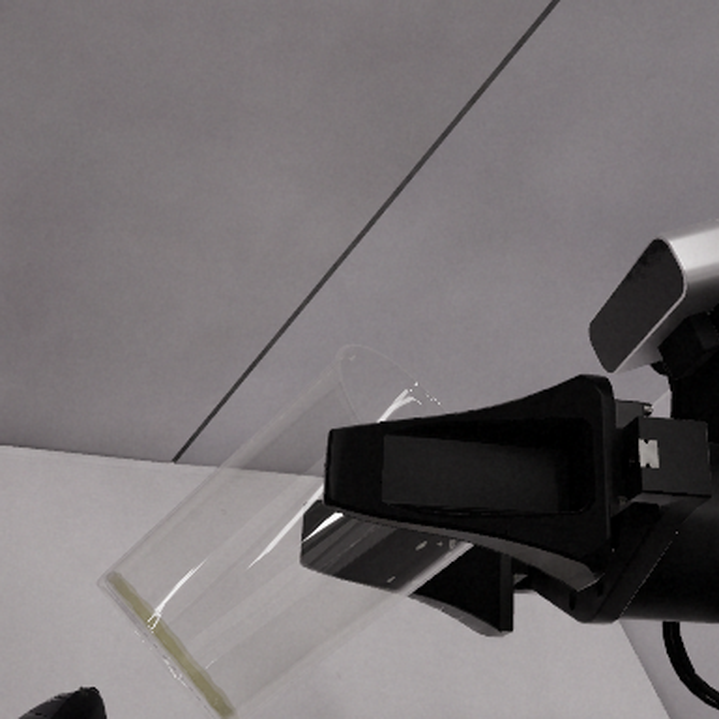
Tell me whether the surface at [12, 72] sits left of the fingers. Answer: yes
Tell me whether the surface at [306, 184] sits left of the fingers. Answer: yes
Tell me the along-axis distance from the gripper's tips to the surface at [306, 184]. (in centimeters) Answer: 43.1 cm
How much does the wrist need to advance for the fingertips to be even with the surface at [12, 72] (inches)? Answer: 13.0 in
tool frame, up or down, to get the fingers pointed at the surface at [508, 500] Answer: down
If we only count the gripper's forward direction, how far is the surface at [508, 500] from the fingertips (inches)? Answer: 5.8 in
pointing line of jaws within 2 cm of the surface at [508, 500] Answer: no
